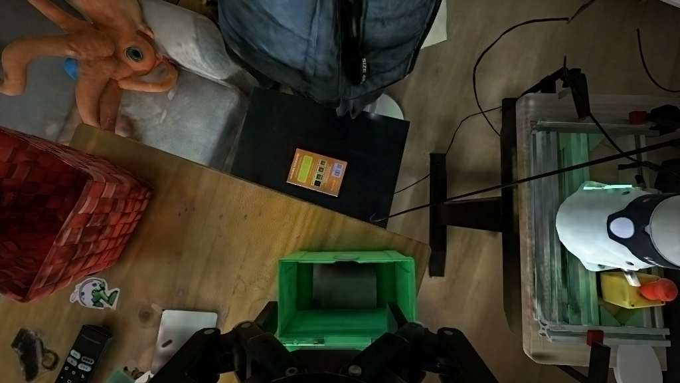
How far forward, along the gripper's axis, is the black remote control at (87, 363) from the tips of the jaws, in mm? around 87 mm
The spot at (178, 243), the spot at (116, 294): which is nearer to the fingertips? the spot at (178, 243)
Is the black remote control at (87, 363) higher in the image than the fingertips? no
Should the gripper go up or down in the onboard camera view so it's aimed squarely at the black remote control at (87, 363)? down
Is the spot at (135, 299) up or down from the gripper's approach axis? down
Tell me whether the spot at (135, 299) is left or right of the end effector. left
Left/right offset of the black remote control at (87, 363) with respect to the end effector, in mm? left: 294 mm
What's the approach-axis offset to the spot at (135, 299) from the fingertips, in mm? around 105 mm
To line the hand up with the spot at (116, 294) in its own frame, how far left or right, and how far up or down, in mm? left: 280 mm, down: 28 mm
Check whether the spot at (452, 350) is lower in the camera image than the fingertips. yes
